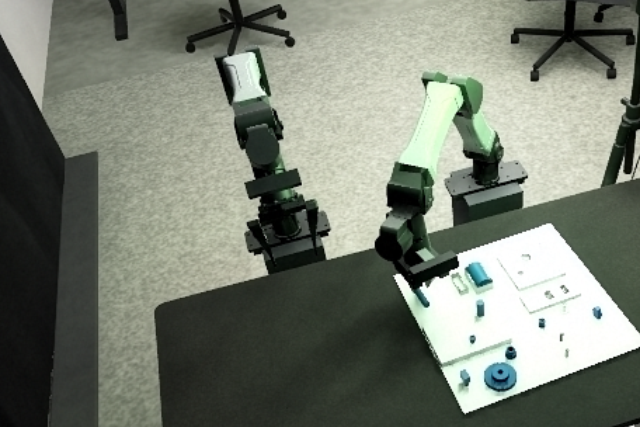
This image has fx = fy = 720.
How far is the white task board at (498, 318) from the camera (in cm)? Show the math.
True size ~ 38.6 cm
Edges: (429, 345), (597, 281)
Size in pixels = sqrt((597 - 429)**2 + (345 - 281)**2) = 180 px
Distance from the camera = focal length * true size / size in pixels = 720 * 38.6 / 180 = 154.4 cm
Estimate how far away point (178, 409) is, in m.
1.393
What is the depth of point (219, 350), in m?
1.488
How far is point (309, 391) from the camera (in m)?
1.395
